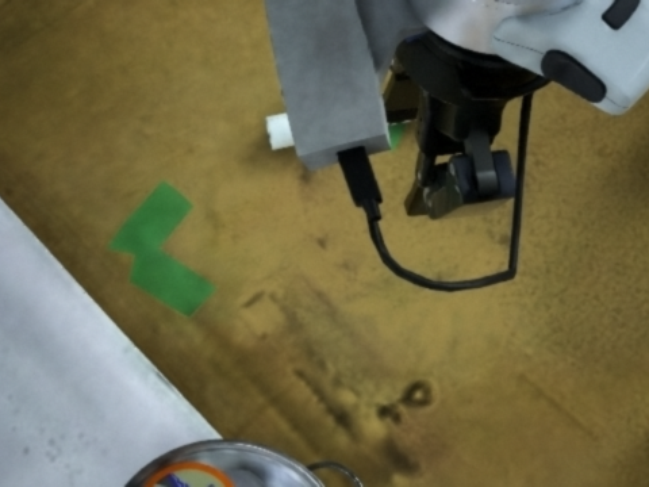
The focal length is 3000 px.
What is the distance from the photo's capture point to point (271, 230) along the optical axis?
1536 mm

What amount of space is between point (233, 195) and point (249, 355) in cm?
8.8

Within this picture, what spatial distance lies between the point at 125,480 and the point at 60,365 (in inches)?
2.73

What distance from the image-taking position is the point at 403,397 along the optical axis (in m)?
1.500

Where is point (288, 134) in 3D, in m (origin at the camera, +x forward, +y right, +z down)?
(1.539, -0.018, -0.056)

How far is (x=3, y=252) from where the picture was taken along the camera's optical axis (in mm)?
1521

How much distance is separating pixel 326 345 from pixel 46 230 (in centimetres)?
15.7

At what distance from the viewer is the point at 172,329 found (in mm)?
1517

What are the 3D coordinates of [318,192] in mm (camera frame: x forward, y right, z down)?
(1543, -3, -26)

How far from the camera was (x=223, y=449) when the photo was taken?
4.731ft

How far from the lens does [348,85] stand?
1.272m

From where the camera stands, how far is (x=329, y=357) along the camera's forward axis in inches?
59.41

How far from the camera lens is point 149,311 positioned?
1.521 metres

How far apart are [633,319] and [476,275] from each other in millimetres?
83
